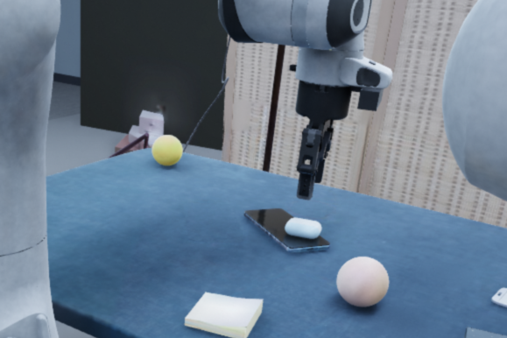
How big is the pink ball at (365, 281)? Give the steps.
Actual size ≈ 6.3 cm
Edges: (336, 281), (388, 281)
Size in the image = 388 - 336 = 52 px
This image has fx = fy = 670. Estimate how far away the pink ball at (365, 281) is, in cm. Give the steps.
Distance = focal length × actual size / size in the image = 670 × 6.3 / 52 = 81.2 cm
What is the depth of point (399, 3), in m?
1.671
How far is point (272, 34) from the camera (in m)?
0.838
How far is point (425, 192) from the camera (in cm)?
176.5
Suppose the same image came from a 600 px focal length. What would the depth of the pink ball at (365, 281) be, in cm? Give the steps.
Distance = focal length × actual size / size in the image = 600 × 6.3 / 52 = 72.7 cm
